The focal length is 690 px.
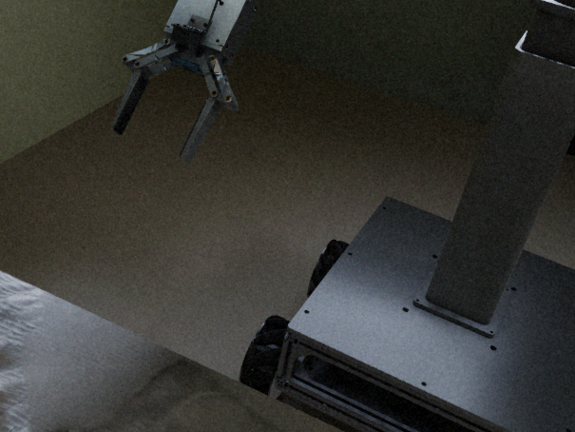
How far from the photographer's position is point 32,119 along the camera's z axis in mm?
2225

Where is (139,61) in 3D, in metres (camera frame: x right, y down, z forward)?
(-0.178, -0.185, 0.833)

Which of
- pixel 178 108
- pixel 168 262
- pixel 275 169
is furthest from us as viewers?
pixel 178 108

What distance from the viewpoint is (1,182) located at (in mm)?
2078

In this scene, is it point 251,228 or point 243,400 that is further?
point 251,228

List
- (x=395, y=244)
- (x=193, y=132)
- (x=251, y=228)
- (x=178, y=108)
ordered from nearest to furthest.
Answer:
(x=193, y=132) → (x=395, y=244) → (x=251, y=228) → (x=178, y=108)

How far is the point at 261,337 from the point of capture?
1.467m

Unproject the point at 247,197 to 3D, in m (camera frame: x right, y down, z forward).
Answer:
(-0.128, -0.059, 2.221)

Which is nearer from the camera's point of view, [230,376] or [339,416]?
[339,416]

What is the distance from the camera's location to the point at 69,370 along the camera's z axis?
0.607m

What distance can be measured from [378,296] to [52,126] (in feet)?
4.630

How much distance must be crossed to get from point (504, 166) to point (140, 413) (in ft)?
2.783

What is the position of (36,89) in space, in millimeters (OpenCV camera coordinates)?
(-788, -396, 2191)

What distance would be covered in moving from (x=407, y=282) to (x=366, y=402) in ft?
0.882

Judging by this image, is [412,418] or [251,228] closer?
[412,418]

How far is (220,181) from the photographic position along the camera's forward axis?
2.273m

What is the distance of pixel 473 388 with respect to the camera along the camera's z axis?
125.3 centimetres

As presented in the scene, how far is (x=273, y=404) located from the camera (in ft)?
2.001

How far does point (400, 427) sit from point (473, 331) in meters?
0.243

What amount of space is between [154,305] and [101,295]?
5.38 inches

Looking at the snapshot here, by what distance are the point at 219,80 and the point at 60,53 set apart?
5.288 ft

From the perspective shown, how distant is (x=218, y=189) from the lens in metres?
2.230

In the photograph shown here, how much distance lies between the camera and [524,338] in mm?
1390
